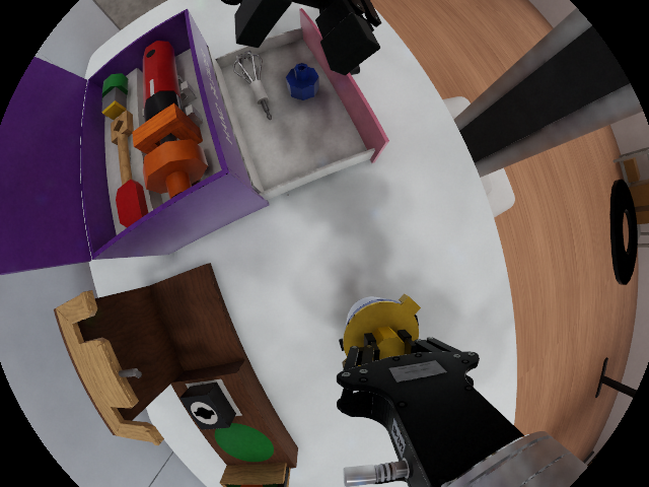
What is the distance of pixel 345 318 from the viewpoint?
0.820 feet

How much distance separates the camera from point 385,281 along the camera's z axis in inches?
9.88

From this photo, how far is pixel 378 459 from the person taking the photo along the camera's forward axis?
250 mm

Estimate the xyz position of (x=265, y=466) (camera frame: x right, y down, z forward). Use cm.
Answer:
(-7.5, 28.2, 20.1)

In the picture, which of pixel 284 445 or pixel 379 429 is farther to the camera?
pixel 379 429

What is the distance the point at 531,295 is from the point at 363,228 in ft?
4.781

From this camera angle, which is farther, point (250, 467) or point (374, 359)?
point (250, 467)

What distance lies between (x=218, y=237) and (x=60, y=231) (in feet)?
0.555

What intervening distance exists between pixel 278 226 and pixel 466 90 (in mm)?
1456

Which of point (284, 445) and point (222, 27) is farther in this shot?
point (222, 27)

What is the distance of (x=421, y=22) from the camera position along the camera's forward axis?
1012 millimetres

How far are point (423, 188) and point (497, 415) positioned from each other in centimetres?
23.8

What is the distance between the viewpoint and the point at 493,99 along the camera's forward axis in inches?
13.31

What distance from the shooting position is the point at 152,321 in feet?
0.712

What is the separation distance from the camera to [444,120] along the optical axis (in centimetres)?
25.4

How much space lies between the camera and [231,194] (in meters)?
0.164

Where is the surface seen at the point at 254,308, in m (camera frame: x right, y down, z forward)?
(-0.078, 0.072, 0.248)
